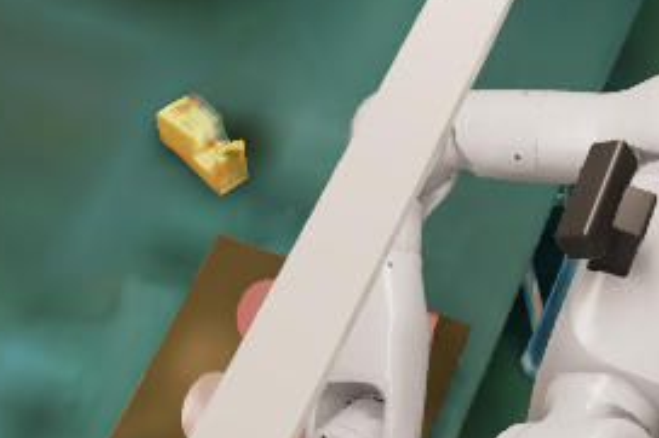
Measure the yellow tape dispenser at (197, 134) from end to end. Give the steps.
Real size ≈ 14.9 cm
Opposite edges: (169, 106), (244, 181)
Size in pixels = sqrt((244 - 169)^2 + (181 - 106)^2) = 106 px
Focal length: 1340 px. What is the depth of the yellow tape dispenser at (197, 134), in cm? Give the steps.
Distance = focal length * real size / size in pixels = 1340 * 14.9 / 106 = 188.4 cm
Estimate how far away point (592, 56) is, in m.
2.027
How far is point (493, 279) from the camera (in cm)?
179.6
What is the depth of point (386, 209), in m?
0.724
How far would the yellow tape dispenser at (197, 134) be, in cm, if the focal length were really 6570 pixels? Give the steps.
Distance = focal length * real size / size in pixels = 6570 * 14.9 / 106 = 923.5 cm
